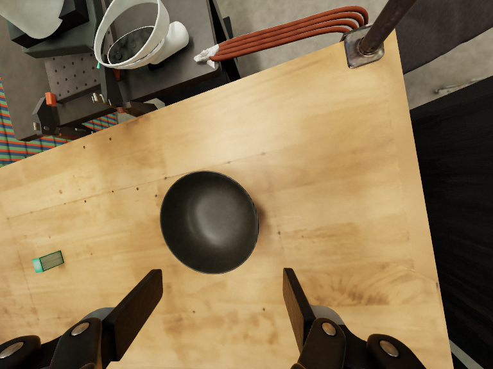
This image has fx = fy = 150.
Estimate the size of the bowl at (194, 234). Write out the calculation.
Physical size: about 17.3 cm
Opposite edges: (209, 170), (209, 274)
Size in pixels = 274 - 170 = 104 px
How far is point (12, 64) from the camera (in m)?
0.365
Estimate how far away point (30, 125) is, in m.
0.369
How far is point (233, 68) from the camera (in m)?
0.758
